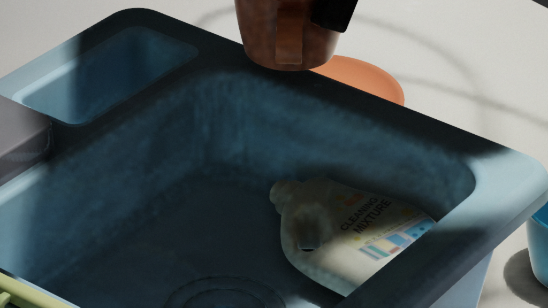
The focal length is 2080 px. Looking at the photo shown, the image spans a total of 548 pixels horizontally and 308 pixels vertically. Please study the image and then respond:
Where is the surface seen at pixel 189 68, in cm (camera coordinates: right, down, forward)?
(-4.3, -4.4, 105.8)

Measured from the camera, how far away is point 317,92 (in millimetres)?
1040

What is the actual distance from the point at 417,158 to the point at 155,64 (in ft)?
0.541

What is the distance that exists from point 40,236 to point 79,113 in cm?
10.8

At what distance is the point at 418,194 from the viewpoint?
1016mm

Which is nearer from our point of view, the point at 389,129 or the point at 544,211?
the point at 389,129

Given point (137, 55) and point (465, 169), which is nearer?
point (465, 169)

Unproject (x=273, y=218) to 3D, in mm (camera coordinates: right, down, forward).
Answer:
(0, 33, 1050)

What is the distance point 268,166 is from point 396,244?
0.111 metres

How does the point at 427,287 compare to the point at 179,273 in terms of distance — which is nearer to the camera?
the point at 427,287

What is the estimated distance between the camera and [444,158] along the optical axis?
3.274ft

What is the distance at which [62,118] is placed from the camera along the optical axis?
1.066 meters

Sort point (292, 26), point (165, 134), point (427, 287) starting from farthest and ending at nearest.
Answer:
point (165, 134)
point (292, 26)
point (427, 287)

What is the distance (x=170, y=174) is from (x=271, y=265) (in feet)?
0.258

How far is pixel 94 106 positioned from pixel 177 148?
57 millimetres

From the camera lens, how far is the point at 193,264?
3.339ft

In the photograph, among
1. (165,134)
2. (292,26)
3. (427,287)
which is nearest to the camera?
(427,287)

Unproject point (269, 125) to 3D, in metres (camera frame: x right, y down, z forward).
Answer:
(-0.002, -0.014, 1.058)

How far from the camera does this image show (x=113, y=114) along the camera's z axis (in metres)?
1.020

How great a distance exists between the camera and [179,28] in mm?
1093

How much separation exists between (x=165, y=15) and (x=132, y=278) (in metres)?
0.167

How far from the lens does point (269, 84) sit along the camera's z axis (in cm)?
105.0

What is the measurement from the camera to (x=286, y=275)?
1.011 meters
